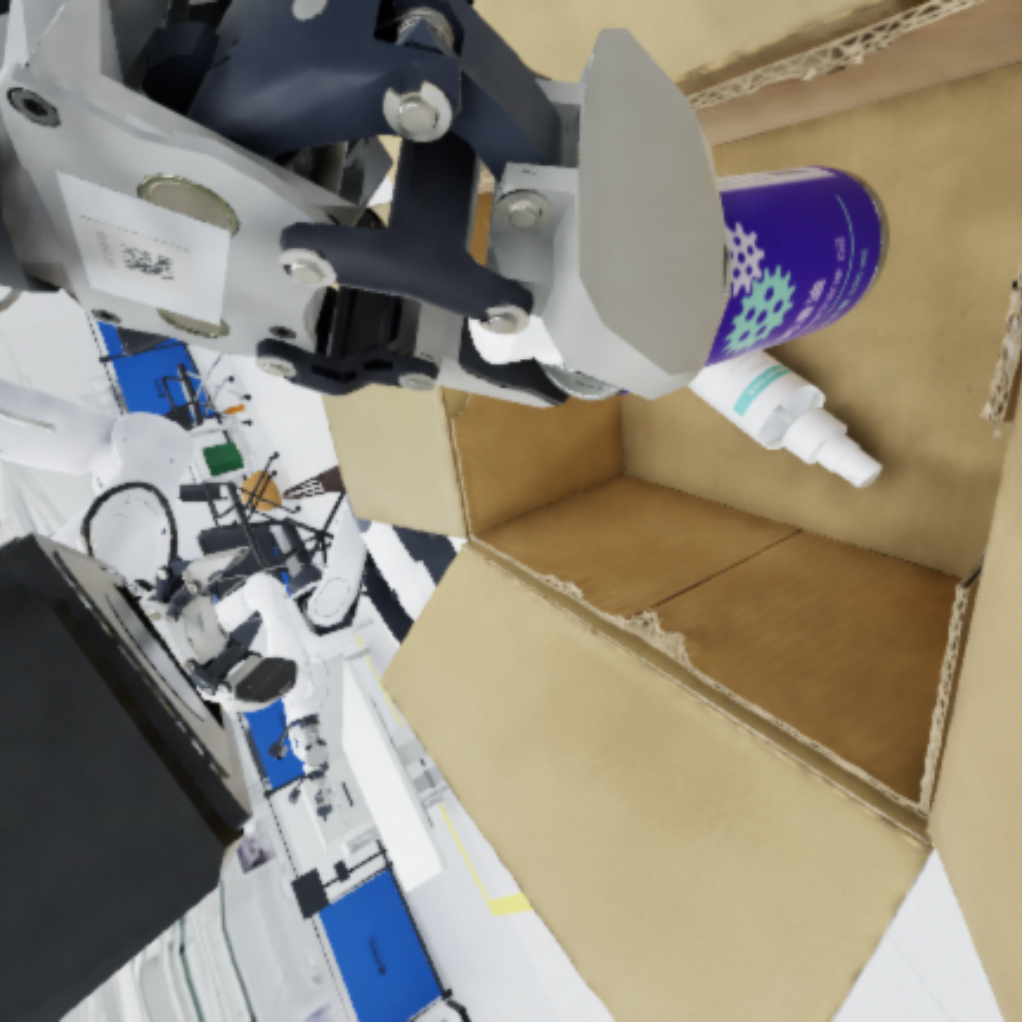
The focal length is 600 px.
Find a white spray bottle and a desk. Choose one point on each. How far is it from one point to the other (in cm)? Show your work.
White spray bottle: at (770, 412), depth: about 32.3 cm
Desk: at (389, 753), depth: about 159.2 cm
Offset in the image plane: about 77.5 cm
Depth offset = 159.2 - 32.3 = 126.9 cm
Distance = sqrt(offset in the image plane^2 + depth offset^2) = sqrt(77.5^2 + 126.9^2) = 148.7 cm
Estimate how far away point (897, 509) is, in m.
0.320
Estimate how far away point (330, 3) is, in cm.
7.8
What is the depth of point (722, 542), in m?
0.374
